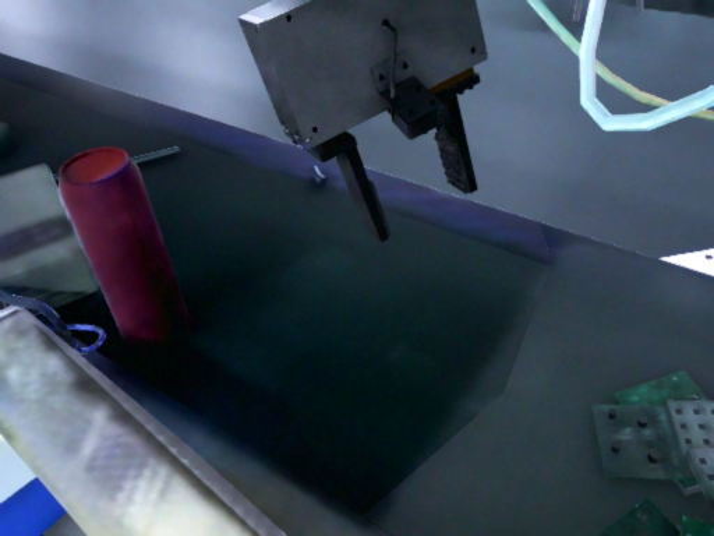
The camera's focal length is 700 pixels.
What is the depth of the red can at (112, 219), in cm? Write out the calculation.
Physical size ≈ 16.2 cm
Endpoints: (88, 149), (155, 346)
Apparent size = √((155 − 88)² + (346 − 149)²) = 208 px
Distance from the camera = focal length × physical size / apparent size = 700 × 16.2 / 208 = 54.5 cm
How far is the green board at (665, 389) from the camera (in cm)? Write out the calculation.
Physical size ≈ 5.8 cm
Endpoints: (613, 396), (697, 385)
Apparent size = √((697 − 613)² + (396 − 385)²) = 85 px
Distance from the camera = focal length × physical size / apparent size = 700 × 5.8 / 85 = 47.8 cm
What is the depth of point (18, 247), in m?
0.610
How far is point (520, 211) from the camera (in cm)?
189.3
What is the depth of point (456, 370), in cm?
52.9
